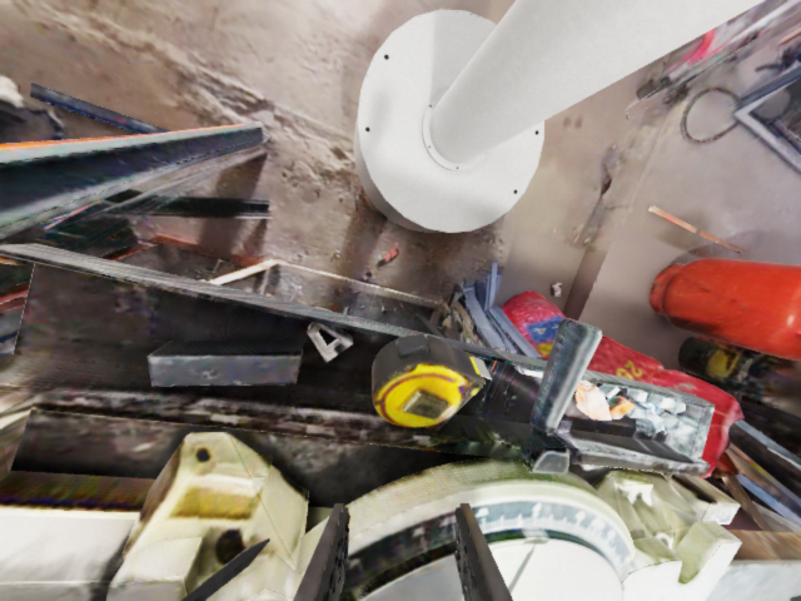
how much further does the gripper need to advance to be level with the dark grey pointed rod at pixel (212, 589)
Measure in metres. Reply in plain English. -> 0.022 m ahead.
How far should you strafe to line up with the dark grey pointed rod at pixel (212, 589) (metres)? Reply in plain English. -> From here, 0.093 m to the left.
The surface at (645, 511): how far in front of the fingers, along the direction the hand points (metres)? Reply in plain English. -> 0.169 m from the fingertips.
fingers to the surface at (63, 366) how far
Measure in metres. Reply in plain English. -> About 0.242 m straight-line.
what sideways move puts the gripper in line with the surface at (645, 511) (metres)? Reply in plain English. -> Approximately 0.245 m to the right.
